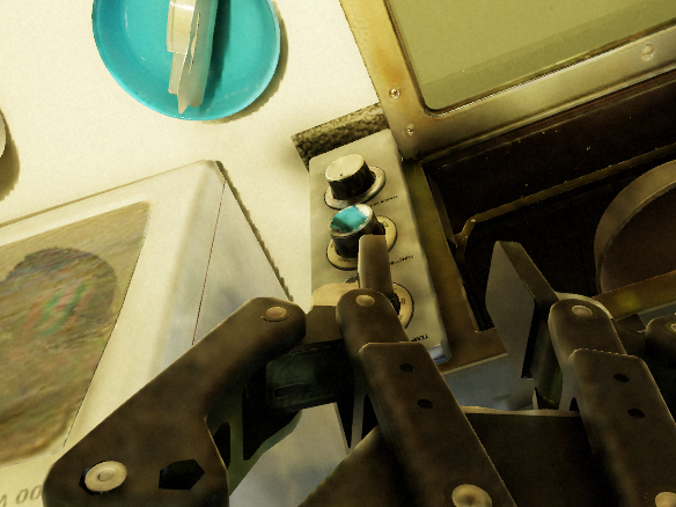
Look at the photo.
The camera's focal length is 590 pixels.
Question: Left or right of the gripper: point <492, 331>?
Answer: Right, no doubt.

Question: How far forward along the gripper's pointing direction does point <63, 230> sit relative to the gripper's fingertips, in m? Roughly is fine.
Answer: Around 0.25 m to go.

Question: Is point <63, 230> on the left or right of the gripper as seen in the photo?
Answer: Confirmed: left.

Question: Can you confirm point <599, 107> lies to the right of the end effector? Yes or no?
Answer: Yes.

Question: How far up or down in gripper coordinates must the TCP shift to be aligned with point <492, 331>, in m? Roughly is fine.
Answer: Move 0.08 m down.

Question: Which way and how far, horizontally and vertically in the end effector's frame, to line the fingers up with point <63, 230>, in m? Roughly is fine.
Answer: It's 0.23 m left and 0.09 m down.

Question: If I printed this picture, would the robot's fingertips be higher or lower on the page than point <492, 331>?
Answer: The robot's fingertips are higher in the picture.

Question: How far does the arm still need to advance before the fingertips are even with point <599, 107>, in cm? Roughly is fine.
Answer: About 25 cm.

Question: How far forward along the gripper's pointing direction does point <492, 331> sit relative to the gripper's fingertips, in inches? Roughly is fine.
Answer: Approximately 4 in.

